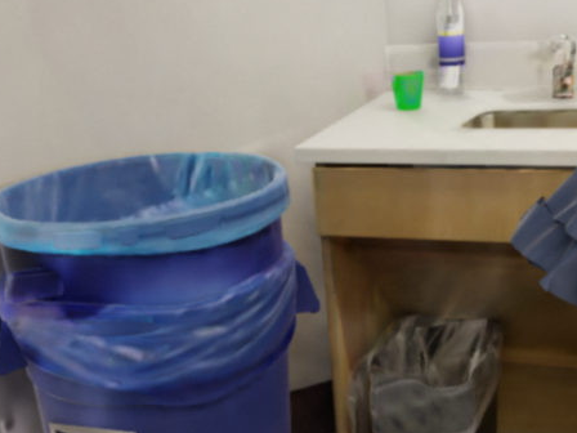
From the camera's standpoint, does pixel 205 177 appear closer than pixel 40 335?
No

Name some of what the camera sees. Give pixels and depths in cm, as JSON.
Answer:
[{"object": "green cup", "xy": [405, 86], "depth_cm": 204.9}, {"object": "clear bottle", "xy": [454, 36], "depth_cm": 216.7}, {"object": "blue trash bin", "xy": [139, 304], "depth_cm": 157.7}]

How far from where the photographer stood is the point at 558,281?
0.77m

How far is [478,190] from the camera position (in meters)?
1.71

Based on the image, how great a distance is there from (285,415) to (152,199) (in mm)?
547

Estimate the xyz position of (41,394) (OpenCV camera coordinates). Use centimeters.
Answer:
(-44.5, 32.2, 173.6)

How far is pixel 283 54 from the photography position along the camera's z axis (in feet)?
7.27

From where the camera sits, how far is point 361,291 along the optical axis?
6.777ft

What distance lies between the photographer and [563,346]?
219.2 cm

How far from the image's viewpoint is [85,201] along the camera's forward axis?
199.5cm

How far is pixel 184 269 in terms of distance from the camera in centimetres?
157.8

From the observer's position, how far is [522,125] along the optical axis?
6.539 feet

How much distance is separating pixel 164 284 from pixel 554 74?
39.95 inches

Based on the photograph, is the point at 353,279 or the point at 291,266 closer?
the point at 291,266

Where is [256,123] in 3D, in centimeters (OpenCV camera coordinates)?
(-7.4, -21.8, 222.7)

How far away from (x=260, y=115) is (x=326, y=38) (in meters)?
0.24

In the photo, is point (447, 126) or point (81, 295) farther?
point (447, 126)

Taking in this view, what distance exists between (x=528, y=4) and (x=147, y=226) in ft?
3.69
